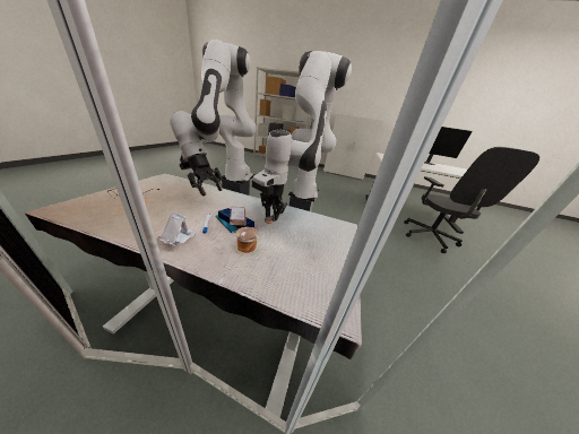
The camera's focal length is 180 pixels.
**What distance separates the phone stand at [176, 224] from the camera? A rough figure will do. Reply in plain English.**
The range from the camera to the phone stand at [176, 224] is 25 inches.

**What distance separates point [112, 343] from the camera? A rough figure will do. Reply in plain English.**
The range from the camera to point [112, 343] is 37 inches.

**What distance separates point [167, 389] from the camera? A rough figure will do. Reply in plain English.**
The range from the camera to point [167, 389] is 32 inches.

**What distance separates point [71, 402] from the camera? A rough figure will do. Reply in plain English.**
The range from the camera to point [71, 402] is 29 inches.

